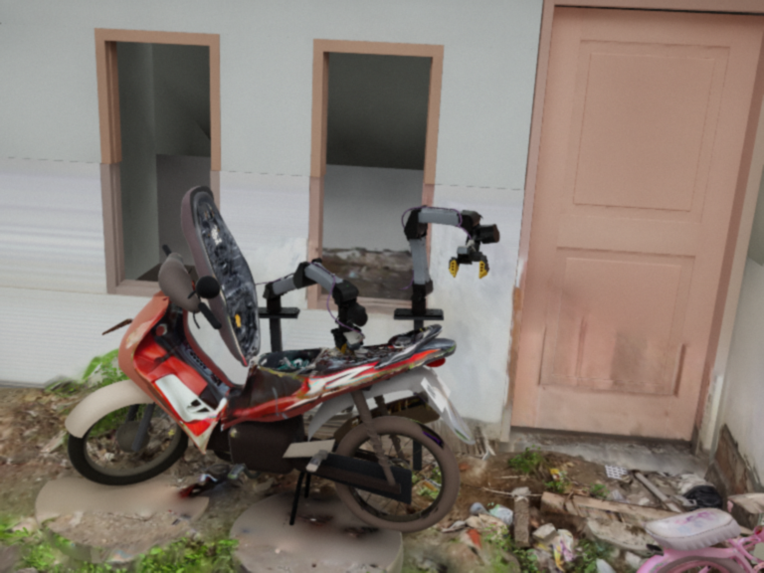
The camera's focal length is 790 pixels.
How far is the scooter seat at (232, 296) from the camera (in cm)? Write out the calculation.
Actual span ≈ 69.8 cm
Edges: (193, 188), (254, 356)
Span in the image = √((254 - 193)² + (356 - 188)²) = 179 px
Depth = focal length · actual span / span in the image = 790 · 69.8 / 179 = 308.1 cm
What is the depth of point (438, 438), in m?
3.04
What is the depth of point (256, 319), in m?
3.19
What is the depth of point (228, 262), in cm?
307.0
